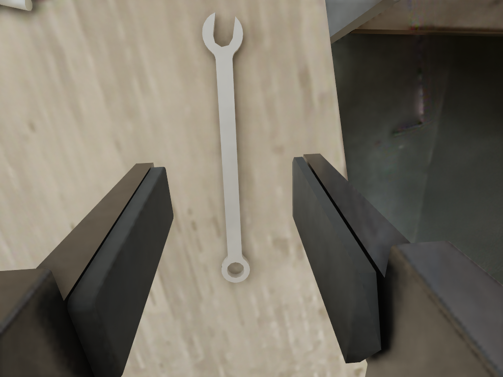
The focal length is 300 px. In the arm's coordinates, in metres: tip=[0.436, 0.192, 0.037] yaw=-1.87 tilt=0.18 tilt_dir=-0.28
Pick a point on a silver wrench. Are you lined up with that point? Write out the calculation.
Silver wrench: at (225, 115)
Going straight down, the gripper lands at: (233, 149)
Gap right in the image: about -0.002 m
Gap up in the image: about 0.016 m
Image right, in the arm's axes = (cos(yaw), sin(yaw)) = (cos(-1.87), sin(-1.87)) = (-0.295, -0.956)
Image up, in the arm's axes = (-sin(yaw), cos(yaw)) = (0.956, -0.295)
Move = gap right * image right + gap up * image up = -0.002 * (-0.295, -0.956) + 0.016 * (0.956, -0.295) = (0.016, -0.003) m
New position = tip + move = (0.436, 0.192) + (0.016, -0.003) = (0.452, 0.189) m
Distance to move = sqrt(0.016^2 + (-0.003)^2) = 0.016 m
Lined up (within 0.02 m)? 0.016 < 0.02, so yes
